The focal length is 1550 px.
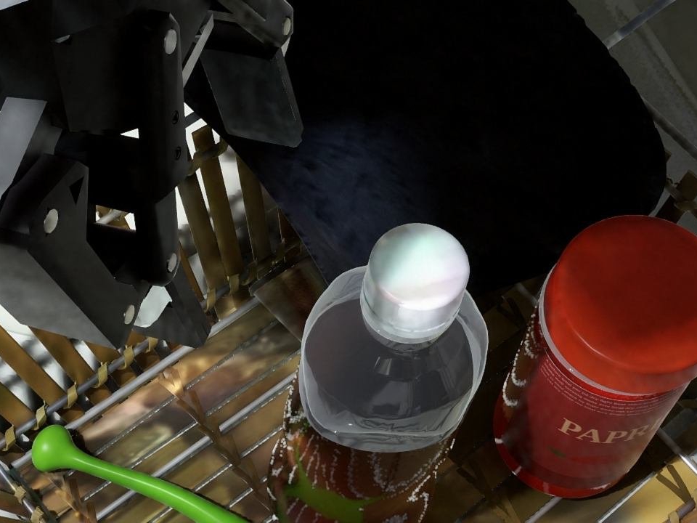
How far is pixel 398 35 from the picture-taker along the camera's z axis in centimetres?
61.9

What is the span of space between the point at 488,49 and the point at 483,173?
5.6cm

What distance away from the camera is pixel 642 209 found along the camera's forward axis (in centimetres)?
61.1

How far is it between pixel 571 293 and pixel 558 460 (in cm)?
9.0

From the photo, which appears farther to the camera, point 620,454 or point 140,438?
point 140,438

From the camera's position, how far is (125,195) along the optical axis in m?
0.343

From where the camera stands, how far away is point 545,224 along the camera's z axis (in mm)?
607

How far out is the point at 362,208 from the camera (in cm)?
58.2

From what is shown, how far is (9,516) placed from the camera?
2.027 ft

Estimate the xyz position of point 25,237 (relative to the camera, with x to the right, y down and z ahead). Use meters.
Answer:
(-0.062, -0.005, 0.297)

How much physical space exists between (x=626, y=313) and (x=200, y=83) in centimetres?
18.4

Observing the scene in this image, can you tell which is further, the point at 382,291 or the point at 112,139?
the point at 382,291

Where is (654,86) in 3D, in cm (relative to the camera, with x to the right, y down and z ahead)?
(14.7, -8.4, 75.2)

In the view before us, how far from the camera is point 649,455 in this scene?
652 millimetres

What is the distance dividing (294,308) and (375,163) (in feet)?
0.232

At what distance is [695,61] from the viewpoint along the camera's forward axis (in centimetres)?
75.0

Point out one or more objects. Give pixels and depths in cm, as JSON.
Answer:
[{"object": "green plastic utensil", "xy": [57, 444], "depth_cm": 61.3}, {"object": "basket", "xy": [226, 288], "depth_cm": 65.5}]

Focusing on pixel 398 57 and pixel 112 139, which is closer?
pixel 112 139
